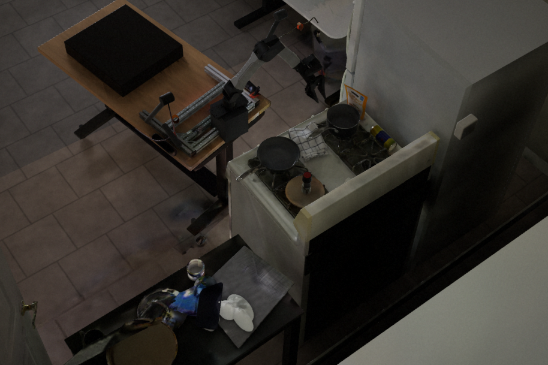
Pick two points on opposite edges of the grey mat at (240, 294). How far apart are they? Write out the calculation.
Physical size ≈ 31.5 cm
Endpoints: (215, 272), (266, 316)
Size in pixels = sqrt((266 - 215)^2 + (316 - 272)^2) = 67 px
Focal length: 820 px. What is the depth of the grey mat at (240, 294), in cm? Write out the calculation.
Depth = focal length * physical size / size in pixels = 820 * 31.5 / 67 = 385.5 cm
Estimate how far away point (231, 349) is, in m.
3.473
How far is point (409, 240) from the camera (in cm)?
426.8
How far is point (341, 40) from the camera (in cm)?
532.1
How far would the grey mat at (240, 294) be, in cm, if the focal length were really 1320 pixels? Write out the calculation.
Depth = focal length * physical size / size in pixels = 1320 * 31.5 / 67 = 620.6 cm
